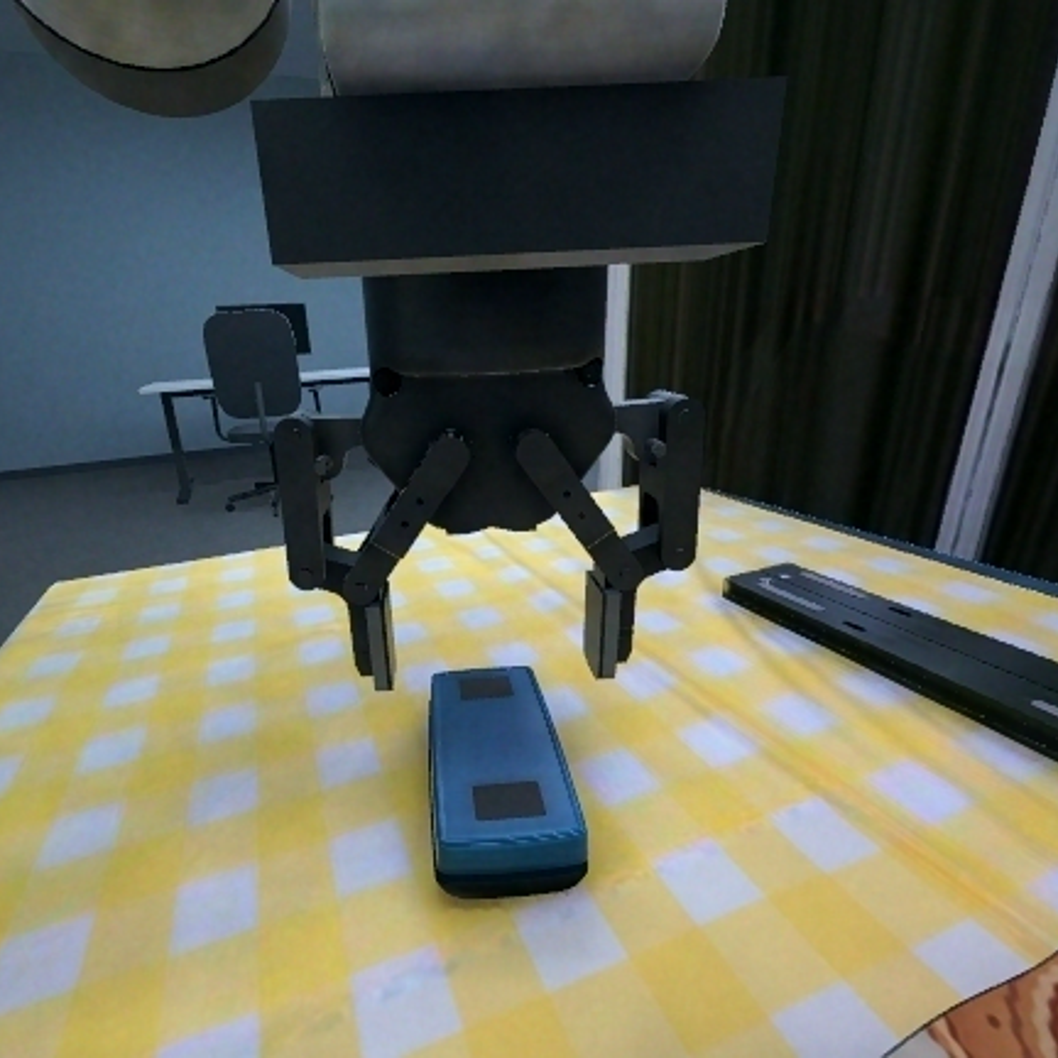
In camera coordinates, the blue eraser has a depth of 23.4 cm.
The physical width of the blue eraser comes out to 5.7 cm.
